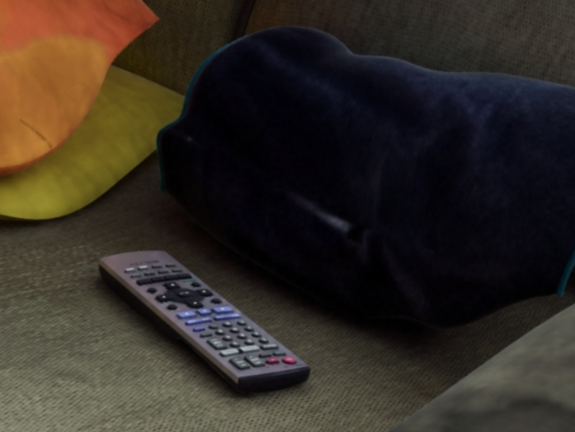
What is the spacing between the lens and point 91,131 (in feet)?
4.665

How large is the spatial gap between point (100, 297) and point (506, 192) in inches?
10.90

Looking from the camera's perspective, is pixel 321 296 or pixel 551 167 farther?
pixel 321 296

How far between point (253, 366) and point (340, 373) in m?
0.064

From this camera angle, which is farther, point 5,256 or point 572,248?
point 5,256

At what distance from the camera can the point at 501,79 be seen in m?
1.223

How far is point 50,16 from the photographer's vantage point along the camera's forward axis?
1.350m

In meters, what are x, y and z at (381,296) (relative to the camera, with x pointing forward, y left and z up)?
(1.186, -0.059, -0.051)

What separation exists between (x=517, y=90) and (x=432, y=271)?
0.444ft

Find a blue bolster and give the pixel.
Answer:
(283, 175)

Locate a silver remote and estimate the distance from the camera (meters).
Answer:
(188, 300), 1.179 meters

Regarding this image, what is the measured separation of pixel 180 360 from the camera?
1132 mm

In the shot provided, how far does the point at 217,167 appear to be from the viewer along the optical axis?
127.4cm

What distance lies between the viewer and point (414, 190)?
46.16 inches

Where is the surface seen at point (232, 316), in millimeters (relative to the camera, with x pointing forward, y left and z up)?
(1161, 34, -62)

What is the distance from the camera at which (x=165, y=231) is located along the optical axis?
1.339 m

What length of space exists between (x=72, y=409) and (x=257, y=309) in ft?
0.649

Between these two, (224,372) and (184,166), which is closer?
(224,372)

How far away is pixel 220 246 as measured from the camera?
1321mm
